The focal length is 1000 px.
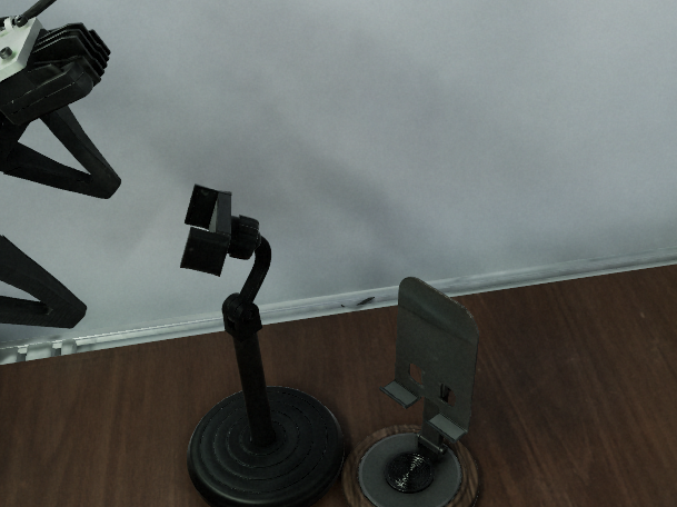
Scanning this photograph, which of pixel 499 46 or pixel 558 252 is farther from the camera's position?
pixel 558 252

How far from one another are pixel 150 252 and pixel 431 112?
26.9 centimetres

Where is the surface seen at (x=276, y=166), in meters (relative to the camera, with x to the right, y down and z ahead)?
(-0.052, -0.072, 0.825)

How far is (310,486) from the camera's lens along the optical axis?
0.688 metres

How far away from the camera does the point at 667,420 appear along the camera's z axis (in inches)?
28.80

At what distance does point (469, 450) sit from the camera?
72.2cm

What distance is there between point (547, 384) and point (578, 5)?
0.955 feet

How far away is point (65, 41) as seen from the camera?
421mm

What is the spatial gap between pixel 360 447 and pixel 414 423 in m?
0.049

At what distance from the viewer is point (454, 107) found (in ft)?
2.670

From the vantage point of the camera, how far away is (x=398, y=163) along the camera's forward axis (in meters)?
0.842

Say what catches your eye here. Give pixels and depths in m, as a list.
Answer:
- grey phone stand (430, 484): 0.689 m
- black phone stand (250, 457): 0.705 m

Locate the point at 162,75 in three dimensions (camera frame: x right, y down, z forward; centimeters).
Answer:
(-13.4, -13.6, 75.6)

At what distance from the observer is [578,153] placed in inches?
33.99

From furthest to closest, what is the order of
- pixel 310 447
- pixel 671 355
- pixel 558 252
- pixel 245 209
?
1. pixel 558 252
2. pixel 245 209
3. pixel 671 355
4. pixel 310 447

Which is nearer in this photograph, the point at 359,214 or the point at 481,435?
the point at 481,435

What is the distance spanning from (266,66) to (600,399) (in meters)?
0.356

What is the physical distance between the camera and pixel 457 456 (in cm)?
70.6
